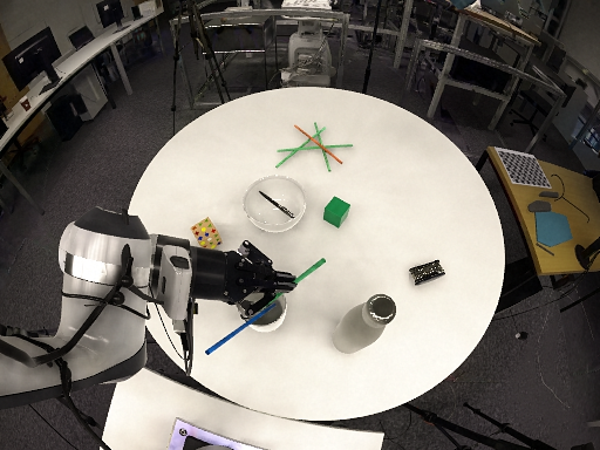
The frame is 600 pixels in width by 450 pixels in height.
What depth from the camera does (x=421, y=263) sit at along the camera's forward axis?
636 millimetres

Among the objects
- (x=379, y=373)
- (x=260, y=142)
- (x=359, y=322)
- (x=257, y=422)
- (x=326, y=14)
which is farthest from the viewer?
(x=326, y=14)

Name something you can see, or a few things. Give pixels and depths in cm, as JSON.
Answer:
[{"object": "grey bottle", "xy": [347, 333], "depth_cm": 39.8}, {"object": "patterned cube", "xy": [203, 236], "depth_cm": 60.6}, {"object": "blue straw", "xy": [224, 340], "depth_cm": 36.5}, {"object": "green cube", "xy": [336, 208], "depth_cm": 66.1}]

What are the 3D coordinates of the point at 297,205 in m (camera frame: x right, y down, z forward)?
(-0.008, -0.050, 0.692)

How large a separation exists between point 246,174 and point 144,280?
59.2 cm

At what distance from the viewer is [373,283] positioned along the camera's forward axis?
60.7 centimetres

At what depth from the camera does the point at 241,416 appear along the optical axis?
442mm

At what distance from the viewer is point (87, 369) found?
15.1 cm

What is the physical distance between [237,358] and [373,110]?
988 millimetres

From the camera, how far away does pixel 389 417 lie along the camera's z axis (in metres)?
0.991

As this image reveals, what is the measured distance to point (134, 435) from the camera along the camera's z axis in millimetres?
388

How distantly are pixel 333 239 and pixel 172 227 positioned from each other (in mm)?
431

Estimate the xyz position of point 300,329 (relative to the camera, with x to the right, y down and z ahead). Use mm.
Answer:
(1, 224, 547)

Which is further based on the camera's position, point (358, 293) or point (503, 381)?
point (503, 381)

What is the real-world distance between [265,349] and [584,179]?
5.887ft

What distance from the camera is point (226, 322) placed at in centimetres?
55.0

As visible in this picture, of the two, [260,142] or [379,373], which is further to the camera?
[260,142]

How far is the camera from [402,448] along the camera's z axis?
89.4 centimetres
